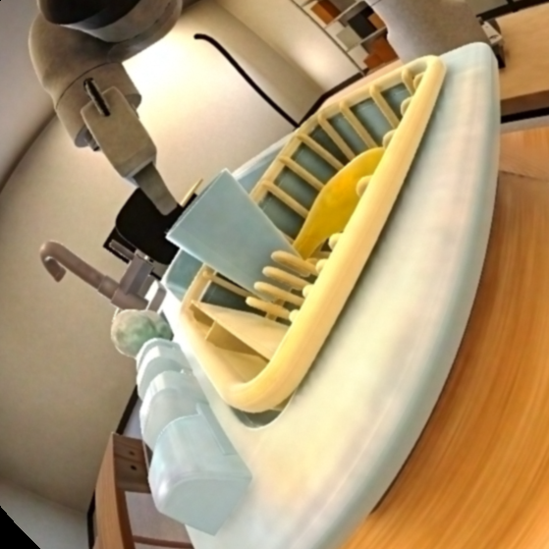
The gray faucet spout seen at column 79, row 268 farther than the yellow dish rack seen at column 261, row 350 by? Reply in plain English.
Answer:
The gray faucet spout seen at column 79, row 268 is farther from the camera than the yellow dish rack seen at column 261, row 350 by 0.166 meters.
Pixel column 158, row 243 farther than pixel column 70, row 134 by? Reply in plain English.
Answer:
Pixel column 158, row 243 is farther from the camera than pixel column 70, row 134 by 1.682 meters.
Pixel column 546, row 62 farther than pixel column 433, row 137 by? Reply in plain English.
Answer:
Pixel column 546, row 62 is farther from the camera than pixel column 433, row 137 by 0.052 meters.
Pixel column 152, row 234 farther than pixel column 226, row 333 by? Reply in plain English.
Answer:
Pixel column 152, row 234 is farther from the camera than pixel column 226, row 333 by 1.724 meters.
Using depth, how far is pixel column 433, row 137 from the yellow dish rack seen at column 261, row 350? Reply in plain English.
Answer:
The 3D distance between pixel column 433, row 137 and the yellow dish rack seen at column 261, row 350 comes to 0.092 meters.
